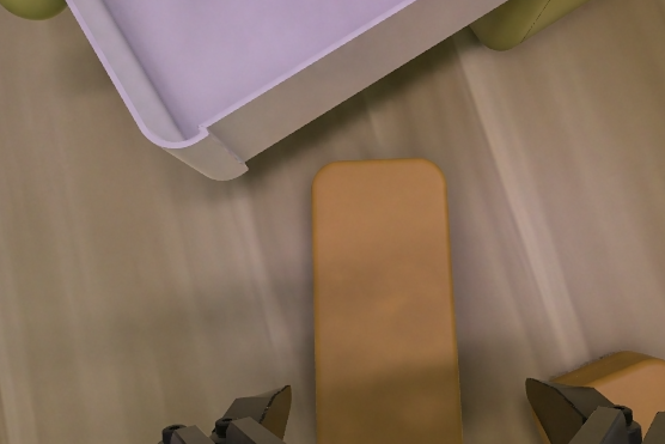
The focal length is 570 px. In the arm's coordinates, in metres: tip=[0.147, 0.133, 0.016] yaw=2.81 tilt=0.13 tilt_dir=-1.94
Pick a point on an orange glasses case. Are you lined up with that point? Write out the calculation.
Orange glasses case: pixel (396, 261)
Going straight down, the gripper lands at: (401, 369)
Error right in the picture ≈ 0.000 m
Error up in the picture ≈ 0.050 m
Picture right, in the arm's axes = (cos(yaw), sin(yaw)) = (cos(2.81), sin(2.81)) = (-0.946, 0.326)
Picture up, in the arm's axes = (-sin(yaw), cos(yaw)) = (-0.326, -0.946)
Move = error right * picture right + error up * picture up = 0.000 * (-0.946, 0.326) + 0.050 * (-0.326, -0.946) = (-0.016, -0.047) m
Target = tip + move = (0.147, 0.133) + (-0.016, -0.047) = (0.131, 0.086) m
Distance to move = sqrt((-0.016)^2 + (-0.047)^2) = 0.050 m
Lined up (within 0.02 m)? 0.050 >= 0.02, so no
